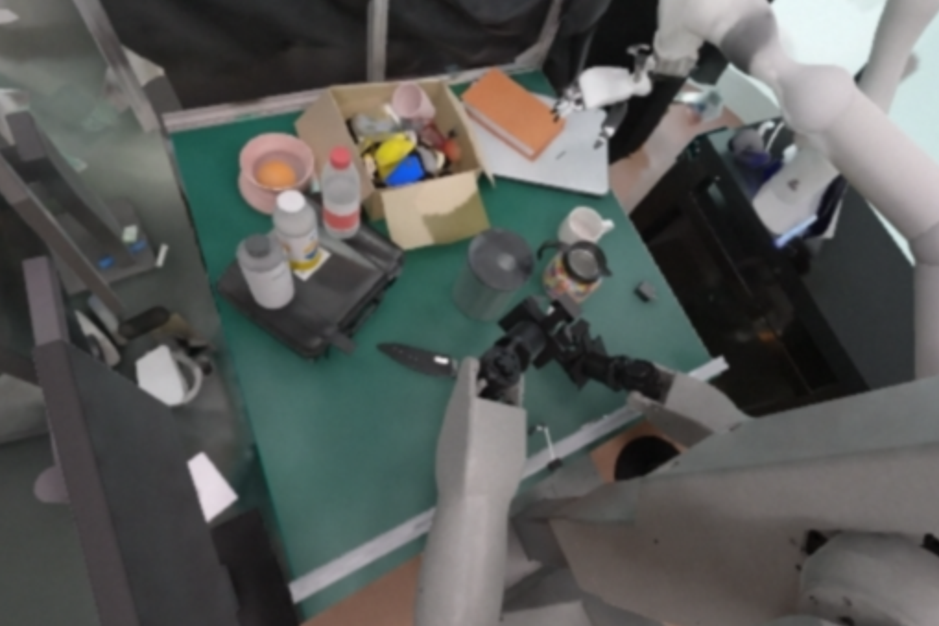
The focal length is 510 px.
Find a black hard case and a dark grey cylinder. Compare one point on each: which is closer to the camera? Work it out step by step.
Black hard case: at (323, 325), depth ≈ 88.0 cm
Dark grey cylinder: at (473, 301), depth ≈ 101.6 cm
Comparison: 88.0 < 101.6
Closer to the camera: black hard case
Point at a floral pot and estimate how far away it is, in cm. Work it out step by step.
Pixel: (576, 277)
Opposite edges: (544, 271), (610, 271)
Size in pixels = 610 - 544 = 66 px
Actual size ≈ 14.4 cm
Distance from the camera = focal length * actual size / size in pixels = 510 * 14.4 / 66 = 111.3 cm
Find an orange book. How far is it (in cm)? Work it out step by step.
Pixel: (491, 96)
Opposite edges: (472, 85), (551, 142)
Size in pixels = sqrt((551 - 472)^2 + (142 - 85)^2) = 97 px
Actual size ≈ 24.7 cm
Distance from the camera = focal length * actual size / size in pixels = 510 * 24.7 / 97 = 129.9 cm
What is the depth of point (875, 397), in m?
0.52
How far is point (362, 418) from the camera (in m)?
0.96
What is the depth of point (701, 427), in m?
0.86
